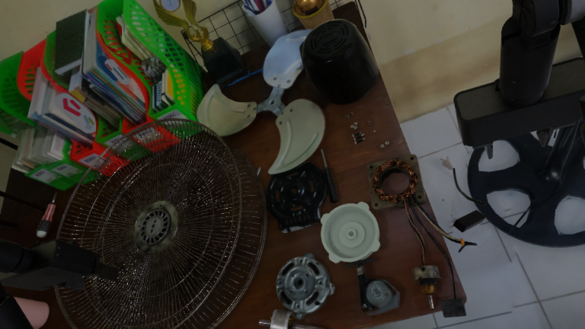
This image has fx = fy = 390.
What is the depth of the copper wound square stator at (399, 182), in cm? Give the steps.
Physical span ≈ 9.6 cm
Edges: (369, 189), (421, 178)
Span in the image = √((421 - 369)² + (189 - 178)²) = 53 px
Depth = focal length × physical span / span in the image = 390 × 9.6 / 53 = 70.6 cm
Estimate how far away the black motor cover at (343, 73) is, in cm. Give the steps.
Physical span ≈ 18.2 cm
Edges: (319, 24), (357, 101)
Span in the image = √((357 - 319)² + (101 - 24)²) = 86 px
Depth = focal length × physical span / span in the image = 390 × 18.2 / 86 = 82.5 cm
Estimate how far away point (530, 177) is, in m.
1.306
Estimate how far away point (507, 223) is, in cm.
127.7
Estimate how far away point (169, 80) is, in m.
0.946
